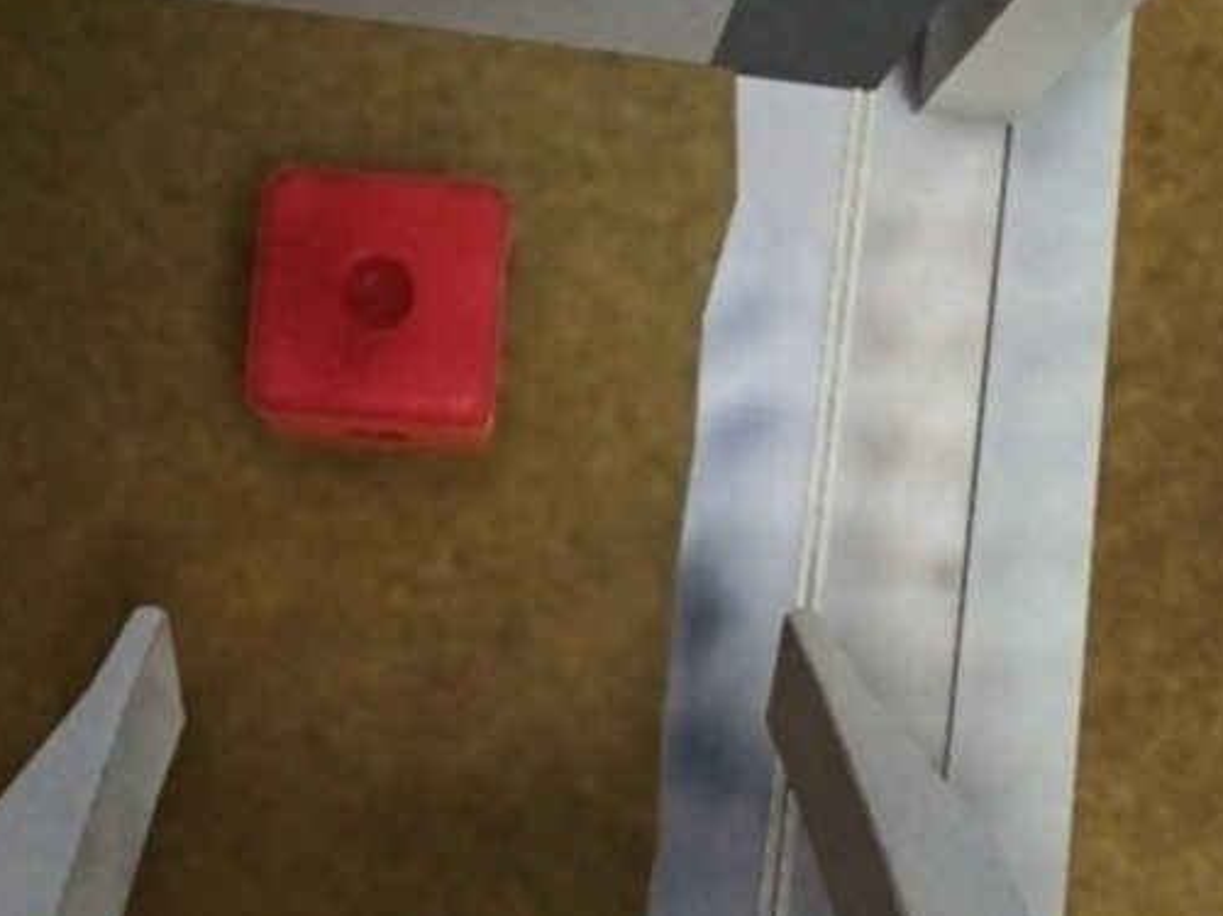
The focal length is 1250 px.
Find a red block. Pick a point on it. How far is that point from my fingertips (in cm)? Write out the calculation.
Where the fingertips would meet: pixel (475, 659), depth ≈ 16.7 cm
Red block: pixel (401, 326), depth ≈ 16.6 cm
Ahead = object depth - fingertip depth = 16.6 - 16.7 = -0.1 cm
Right of the fingertips ≈ -1.0 cm
Down from the fingertips ≈ -4.4 cm
Total distance = √(ahead² + right² + down²) = √((-0.1)² + (-1.0)² + (-4.4)²) = 4.5 cm
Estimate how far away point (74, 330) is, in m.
0.200
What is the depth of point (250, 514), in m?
0.197
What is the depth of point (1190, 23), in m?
0.457
